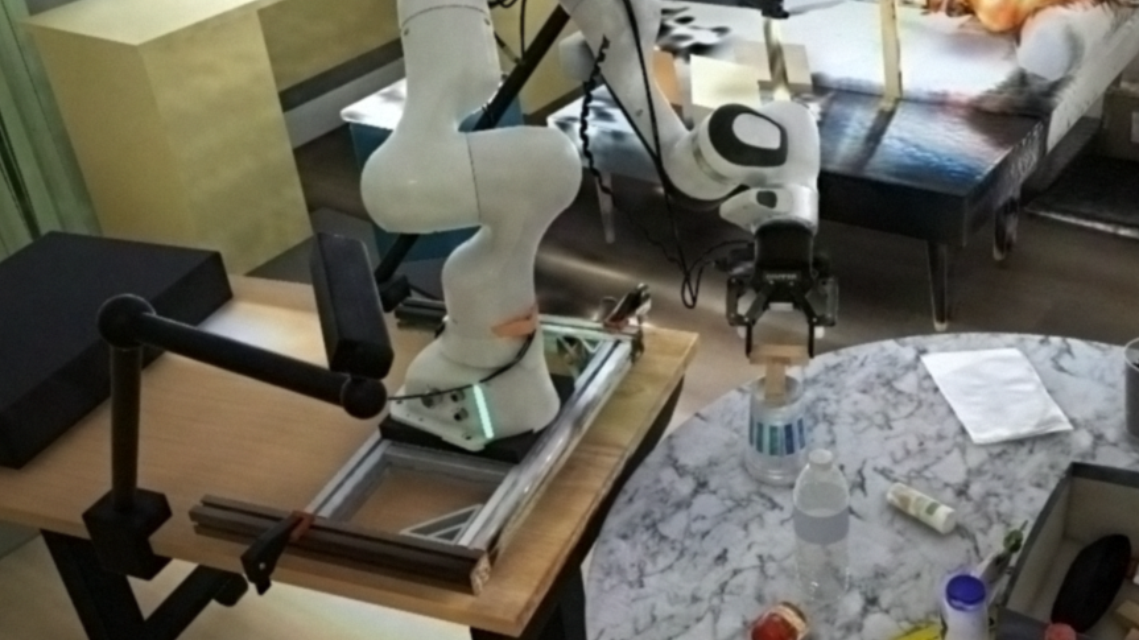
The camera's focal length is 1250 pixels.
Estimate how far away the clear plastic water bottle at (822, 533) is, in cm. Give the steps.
True size ≈ 6.2 cm
Edge pixels: (794, 533), (849, 533)
Size in pixels = 849 - 794 = 55 px
Distance from the camera = focal length × true size / size in pixels = 1250 × 6.2 / 55 = 140.9 cm
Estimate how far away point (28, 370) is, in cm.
176.4
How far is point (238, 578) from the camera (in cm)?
258.7
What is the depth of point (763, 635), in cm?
138.0
